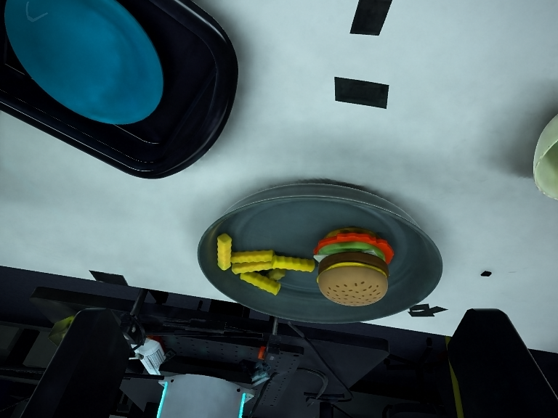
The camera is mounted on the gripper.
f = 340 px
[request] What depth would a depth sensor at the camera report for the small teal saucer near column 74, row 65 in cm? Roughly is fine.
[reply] Judging by eye, the small teal saucer near column 74, row 65 is 24 centimetres from the camera.
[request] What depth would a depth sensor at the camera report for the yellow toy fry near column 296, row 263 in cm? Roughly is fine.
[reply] Judging by eye, the yellow toy fry near column 296, row 263 is 38 centimetres from the camera.
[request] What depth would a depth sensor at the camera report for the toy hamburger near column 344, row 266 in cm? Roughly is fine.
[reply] Judging by eye, the toy hamburger near column 344, row 266 is 31 centimetres from the camera.
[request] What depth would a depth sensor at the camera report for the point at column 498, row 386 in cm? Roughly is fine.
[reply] Judging by eye, the point at column 498, row 386 is 7 centimetres from the camera.
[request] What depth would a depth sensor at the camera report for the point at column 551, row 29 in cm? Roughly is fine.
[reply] Judging by eye, the point at column 551, row 29 is 19 centimetres from the camera.
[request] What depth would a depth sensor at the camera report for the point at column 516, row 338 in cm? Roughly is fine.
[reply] Judging by eye, the point at column 516, row 338 is 7 centimetres from the camera.
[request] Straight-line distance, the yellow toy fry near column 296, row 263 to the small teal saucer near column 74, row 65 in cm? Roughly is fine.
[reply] From the yellow toy fry near column 296, row 263 to the small teal saucer near column 74, row 65 it is 27 centimetres.
